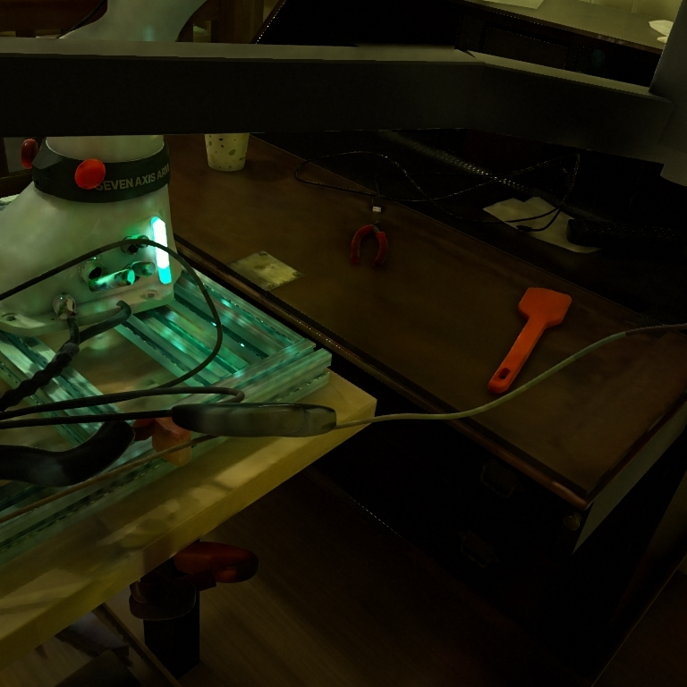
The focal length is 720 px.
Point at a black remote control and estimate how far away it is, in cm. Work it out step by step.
Position in the image: (595, 233)
Endpoints: (565, 231), (681, 242)
Size in the image = √((681 - 565)² + (242 - 231)²) = 117 px
Real size ≈ 16.4 cm
Depth = focal length × real size / size in the image = 720 × 16.4 / 117 = 100.9 cm
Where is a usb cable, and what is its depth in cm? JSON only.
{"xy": [377, 203], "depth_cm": 108.4}
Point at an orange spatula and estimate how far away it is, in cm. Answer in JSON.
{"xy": [541, 306], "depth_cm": 87.6}
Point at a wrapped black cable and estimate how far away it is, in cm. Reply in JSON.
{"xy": [64, 358], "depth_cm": 64.0}
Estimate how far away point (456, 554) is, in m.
1.31
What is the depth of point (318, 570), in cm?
150.9
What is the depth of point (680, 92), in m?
0.23
